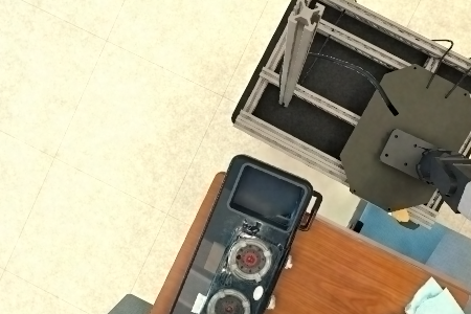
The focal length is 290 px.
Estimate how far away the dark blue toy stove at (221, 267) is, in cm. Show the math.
Actual size ≈ 17.7 cm
Edges: (192, 255), (274, 290)
Apparent size = √((274 - 192)² + (290 - 255)²) = 89 px
Depth = focal length · actual size / apparent size = 290 · 17.7 / 89 = 57.7 cm
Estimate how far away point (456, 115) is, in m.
0.562
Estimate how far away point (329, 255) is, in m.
0.607
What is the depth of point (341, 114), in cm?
59.3
